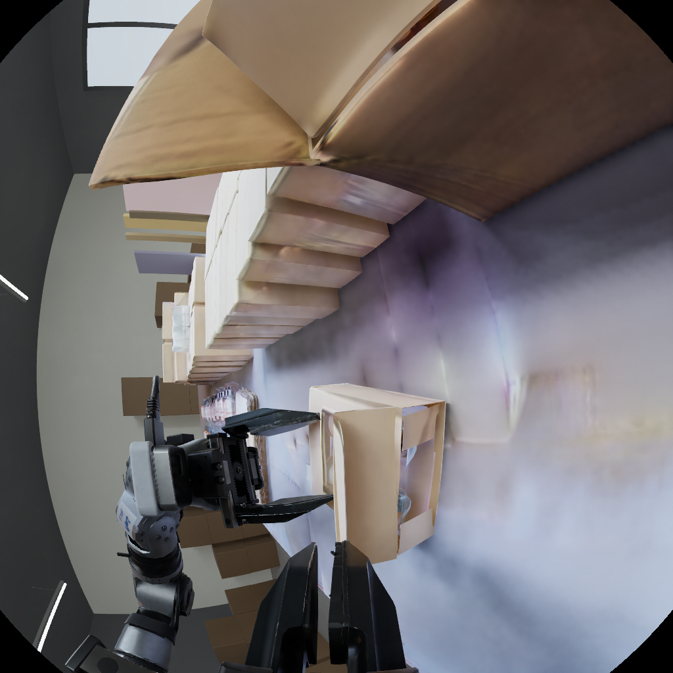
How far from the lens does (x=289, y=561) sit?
0.080 m

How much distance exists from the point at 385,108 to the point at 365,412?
0.400 feet

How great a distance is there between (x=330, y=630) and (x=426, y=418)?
11.6 cm

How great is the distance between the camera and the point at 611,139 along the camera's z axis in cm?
6.1

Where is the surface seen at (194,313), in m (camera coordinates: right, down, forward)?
(-0.241, -0.040, 0.468)

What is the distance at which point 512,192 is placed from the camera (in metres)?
0.106

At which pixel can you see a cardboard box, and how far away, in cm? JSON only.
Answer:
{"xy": [366, 482], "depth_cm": 13.5}

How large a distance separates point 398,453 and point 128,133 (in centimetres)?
18.5

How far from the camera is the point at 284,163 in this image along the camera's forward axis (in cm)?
8.4

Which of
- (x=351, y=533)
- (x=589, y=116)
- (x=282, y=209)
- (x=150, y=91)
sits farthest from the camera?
(x=282, y=209)

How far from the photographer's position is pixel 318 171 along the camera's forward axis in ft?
0.442

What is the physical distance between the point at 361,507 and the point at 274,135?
0.166 meters

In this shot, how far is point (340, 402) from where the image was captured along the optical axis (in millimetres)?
186

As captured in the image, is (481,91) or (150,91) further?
(150,91)

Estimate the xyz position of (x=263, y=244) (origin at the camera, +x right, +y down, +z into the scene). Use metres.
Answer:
(-0.048, -0.060, 0.187)

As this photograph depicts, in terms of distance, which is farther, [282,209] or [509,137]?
[282,209]

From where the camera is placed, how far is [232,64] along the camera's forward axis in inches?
3.63

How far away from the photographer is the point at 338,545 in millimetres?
96
